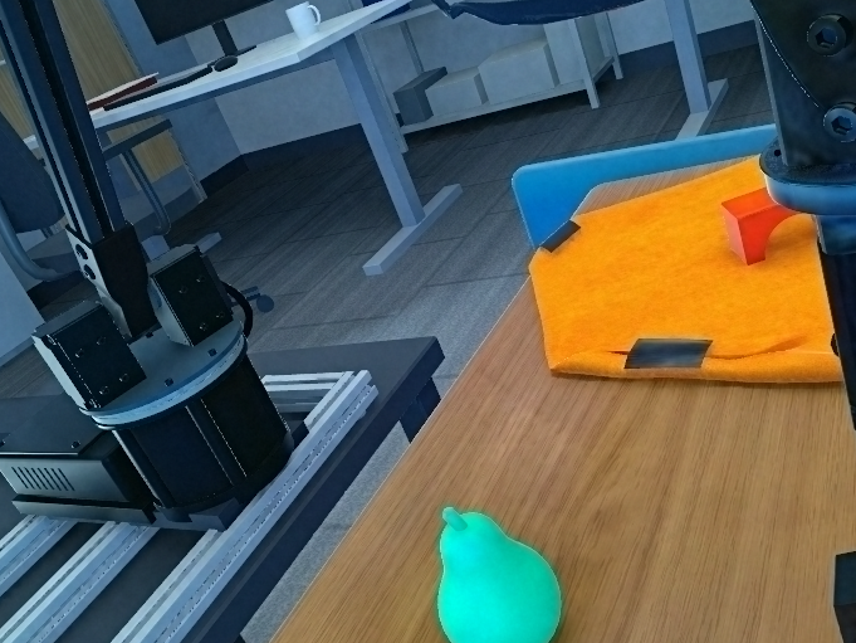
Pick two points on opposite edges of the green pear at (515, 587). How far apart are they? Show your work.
Real size ≈ 4.0 cm
Edge pixels: (440, 586), (559, 589)
Size in pixels = √((559 − 440)² + (589 − 586)²) = 119 px
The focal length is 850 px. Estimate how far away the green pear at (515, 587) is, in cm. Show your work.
Distance = focal length × real size / size in pixels = 850 × 4.0 / 119 = 28.6 cm
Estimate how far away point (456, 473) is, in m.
0.40
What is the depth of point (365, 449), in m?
0.56
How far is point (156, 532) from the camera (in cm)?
53.8
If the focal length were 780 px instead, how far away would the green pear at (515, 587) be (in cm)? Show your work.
Distance = focal length × real size / size in pixels = 780 × 4.0 / 119 = 26.2 cm
